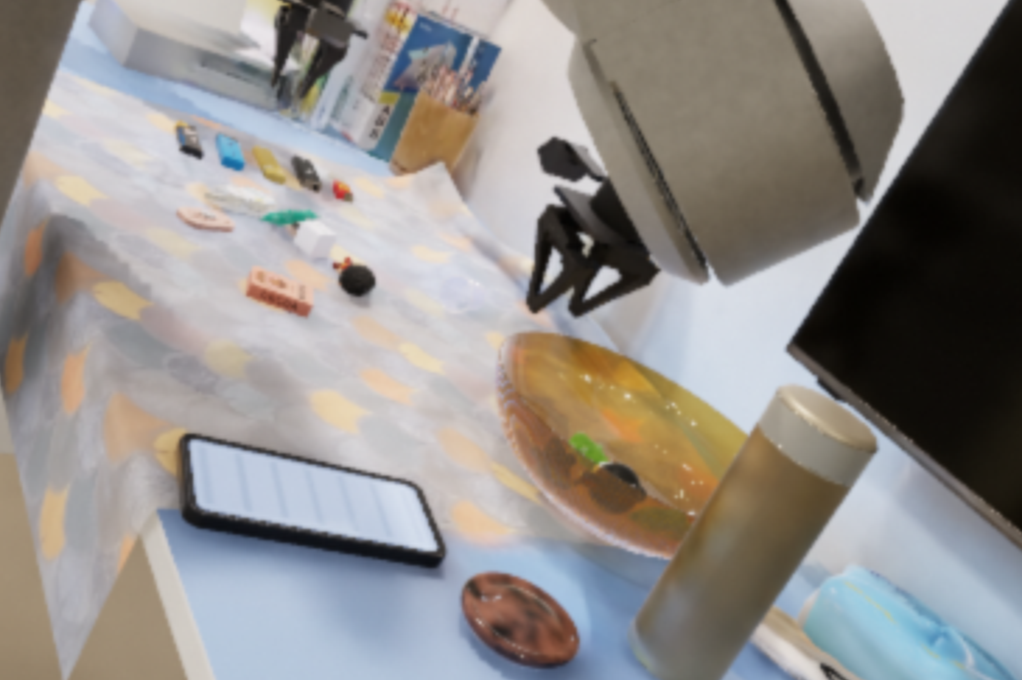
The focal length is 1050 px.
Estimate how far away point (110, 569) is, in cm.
59.4
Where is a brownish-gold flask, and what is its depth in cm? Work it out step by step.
Position in the image: (718, 589)
Edges: (686, 537), (777, 596)
Size in pixels = √((777 - 686)² + (596 - 537)²) = 108 px
Real size ≈ 6.6 cm
Depth = focal length · real size / size in pixels = 1050 · 6.6 / 108 = 64.2 cm
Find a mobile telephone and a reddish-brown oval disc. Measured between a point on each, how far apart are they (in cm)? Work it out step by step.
Mobile telephone: pixel (259, 488), depth ≈ 62.0 cm
Reddish-brown oval disc: pixel (533, 617), depth ≈ 62.7 cm
Offset in the image plane ≈ 17.9 cm
Depth offset = 62.7 - 62.0 = 0.7 cm
Straight-line distance = √(offset in the image plane² + depth offset²) = √(17.9² + 0.7²) = 17.9 cm
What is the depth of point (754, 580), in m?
0.64
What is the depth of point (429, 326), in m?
1.02
